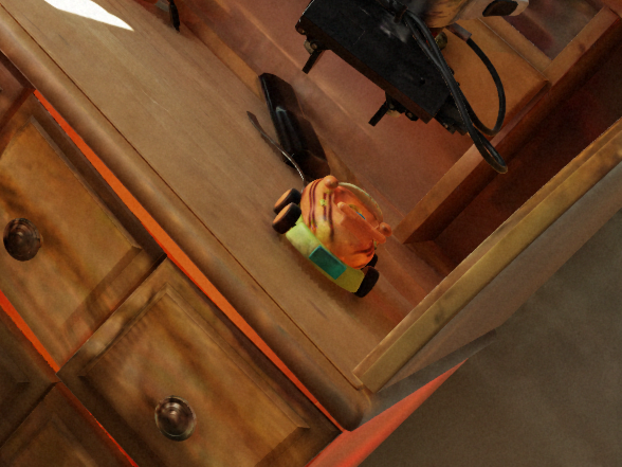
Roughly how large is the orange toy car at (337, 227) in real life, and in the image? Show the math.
Physical span ≈ 9.8 cm
Opposite edges: (292, 187), (376, 261)
Apparent span = sqrt((376 - 292)^2 + (261 - 187)^2) = 112 px
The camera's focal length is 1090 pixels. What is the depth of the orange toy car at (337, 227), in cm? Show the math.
Depth = focal length * physical span / apparent span = 1090 * 9.8 / 112 = 95.4 cm
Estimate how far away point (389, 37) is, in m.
0.868
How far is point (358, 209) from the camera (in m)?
0.923
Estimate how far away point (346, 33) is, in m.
0.865
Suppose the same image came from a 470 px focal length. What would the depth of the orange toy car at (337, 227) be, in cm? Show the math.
Depth = focal length * physical span / apparent span = 470 * 9.8 / 112 = 41.1 cm
